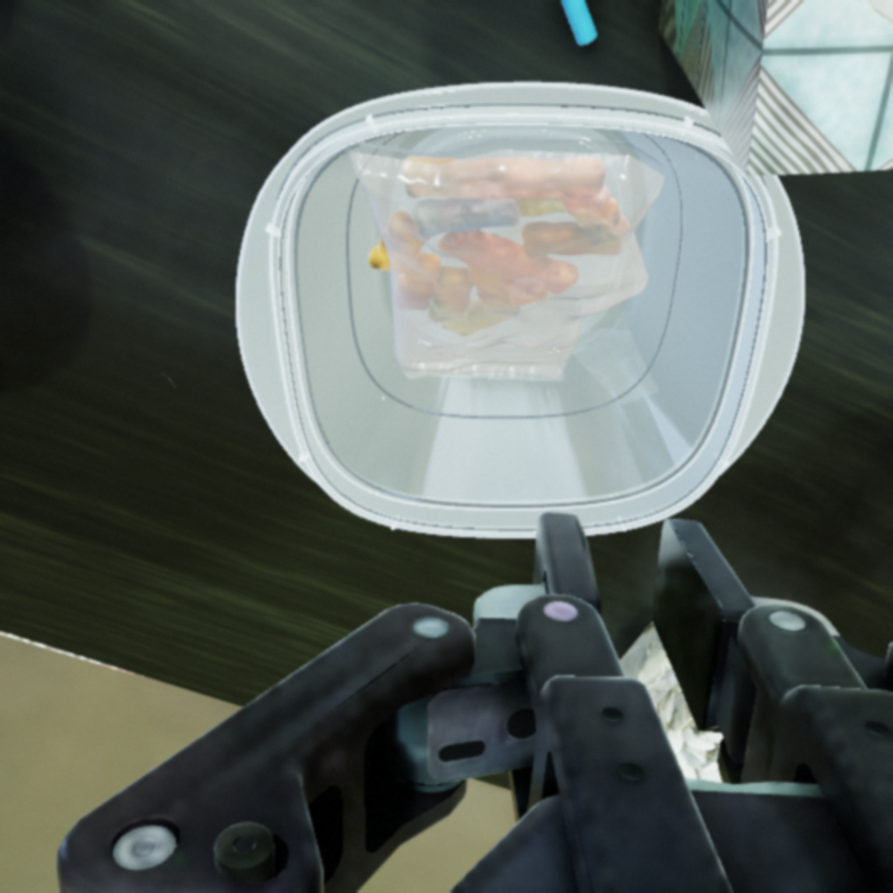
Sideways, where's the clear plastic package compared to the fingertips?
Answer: Left by 16mm.
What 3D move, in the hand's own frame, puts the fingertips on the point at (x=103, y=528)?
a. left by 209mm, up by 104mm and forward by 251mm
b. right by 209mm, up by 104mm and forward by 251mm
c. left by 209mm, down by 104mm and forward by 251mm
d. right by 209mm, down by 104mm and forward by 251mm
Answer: c
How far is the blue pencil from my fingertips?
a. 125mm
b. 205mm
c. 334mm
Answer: b
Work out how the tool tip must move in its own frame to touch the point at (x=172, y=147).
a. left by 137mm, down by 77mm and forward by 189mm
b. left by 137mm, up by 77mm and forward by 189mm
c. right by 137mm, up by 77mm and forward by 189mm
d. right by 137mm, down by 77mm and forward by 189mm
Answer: b
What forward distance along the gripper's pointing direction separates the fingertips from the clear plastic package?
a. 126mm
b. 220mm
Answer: a
